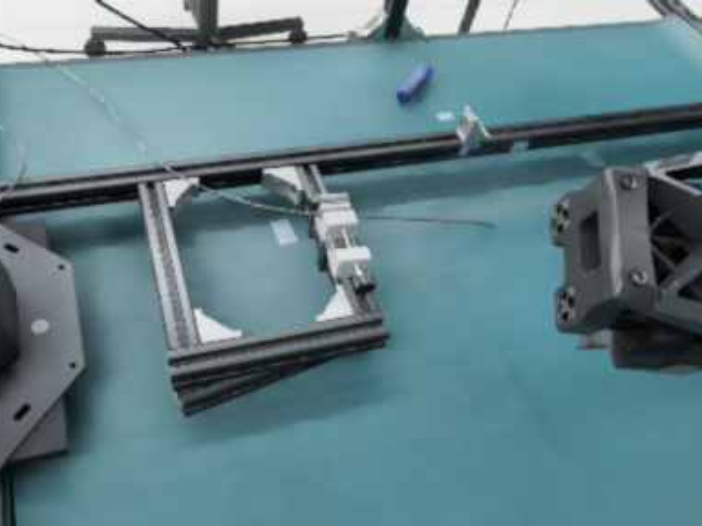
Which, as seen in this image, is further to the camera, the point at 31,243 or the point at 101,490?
the point at 31,243

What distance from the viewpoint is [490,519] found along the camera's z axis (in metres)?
0.420

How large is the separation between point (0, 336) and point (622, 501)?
41.7 centimetres

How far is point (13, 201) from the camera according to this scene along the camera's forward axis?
1.496 feet

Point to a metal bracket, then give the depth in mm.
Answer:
[467, 130], 577 mm

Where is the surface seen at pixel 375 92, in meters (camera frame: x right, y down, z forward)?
(0.025, -0.179, 0.669)

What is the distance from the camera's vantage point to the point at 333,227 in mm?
468

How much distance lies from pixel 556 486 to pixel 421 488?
0.096 meters

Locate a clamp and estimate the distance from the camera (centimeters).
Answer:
(339, 221), 46.9 centimeters

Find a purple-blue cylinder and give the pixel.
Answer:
(423, 68)

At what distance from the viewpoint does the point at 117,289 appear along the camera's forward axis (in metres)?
0.468

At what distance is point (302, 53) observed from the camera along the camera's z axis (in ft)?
2.254

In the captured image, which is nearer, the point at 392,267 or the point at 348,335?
the point at 348,335

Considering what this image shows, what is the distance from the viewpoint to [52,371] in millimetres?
390

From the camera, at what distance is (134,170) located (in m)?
0.491

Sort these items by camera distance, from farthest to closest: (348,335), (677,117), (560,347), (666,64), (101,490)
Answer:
(666,64)
(677,117)
(560,347)
(348,335)
(101,490)

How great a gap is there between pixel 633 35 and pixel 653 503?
2.020 feet

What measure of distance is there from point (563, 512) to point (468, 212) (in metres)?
0.264

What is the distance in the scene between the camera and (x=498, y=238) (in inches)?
22.61

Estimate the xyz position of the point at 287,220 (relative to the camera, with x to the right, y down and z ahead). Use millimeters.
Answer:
(-54, -37, 541)
